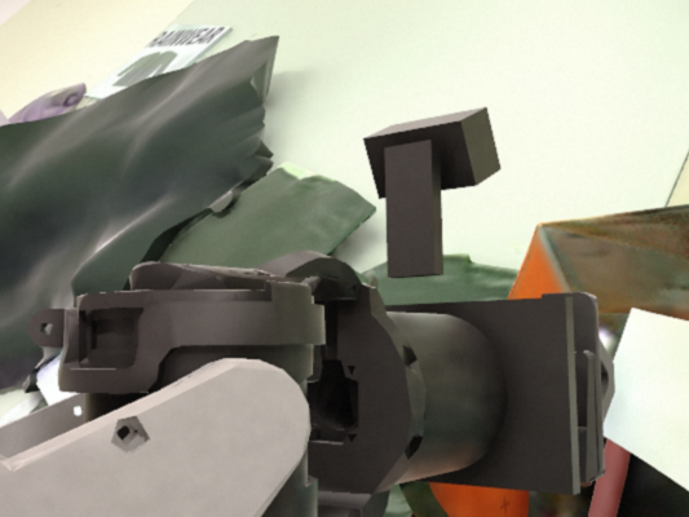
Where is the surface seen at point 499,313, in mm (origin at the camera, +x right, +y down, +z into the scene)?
(54, 19, 315)

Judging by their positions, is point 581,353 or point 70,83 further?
point 70,83

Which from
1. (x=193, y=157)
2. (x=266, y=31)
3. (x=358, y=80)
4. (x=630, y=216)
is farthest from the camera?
(x=266, y=31)

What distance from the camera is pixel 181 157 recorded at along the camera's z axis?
3.518 feet

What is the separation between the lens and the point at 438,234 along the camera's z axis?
319 millimetres

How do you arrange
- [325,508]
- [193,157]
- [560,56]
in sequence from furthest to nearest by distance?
1. [193,157]
2. [560,56]
3. [325,508]

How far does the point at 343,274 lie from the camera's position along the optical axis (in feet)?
0.859

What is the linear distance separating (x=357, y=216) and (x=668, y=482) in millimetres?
439

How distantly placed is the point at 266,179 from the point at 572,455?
767mm

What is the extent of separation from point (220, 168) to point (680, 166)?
0.535 meters

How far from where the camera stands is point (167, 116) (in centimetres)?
112.0

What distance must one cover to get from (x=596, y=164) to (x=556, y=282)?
9.54 inches

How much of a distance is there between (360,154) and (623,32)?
304mm

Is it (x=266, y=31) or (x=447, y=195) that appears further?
(x=266, y=31)

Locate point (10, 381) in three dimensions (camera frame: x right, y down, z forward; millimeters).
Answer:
(-365, 135, 983)

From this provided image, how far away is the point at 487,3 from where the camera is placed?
1.144m

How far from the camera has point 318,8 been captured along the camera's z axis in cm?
145.0

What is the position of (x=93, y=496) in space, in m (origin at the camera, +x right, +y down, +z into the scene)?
(-0.050, 0.047, 0.177)

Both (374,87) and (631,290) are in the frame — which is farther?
(374,87)

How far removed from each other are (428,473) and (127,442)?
0.134 m

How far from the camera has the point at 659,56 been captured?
2.820 ft

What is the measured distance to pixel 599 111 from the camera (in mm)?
839

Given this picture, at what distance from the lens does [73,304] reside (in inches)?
38.44
